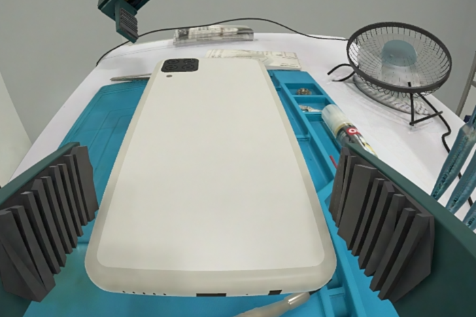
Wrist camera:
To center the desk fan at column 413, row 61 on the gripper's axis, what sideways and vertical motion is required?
256 millimetres to the right and 64 millimetres up.
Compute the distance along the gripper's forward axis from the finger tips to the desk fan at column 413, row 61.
About 220 millimetres.
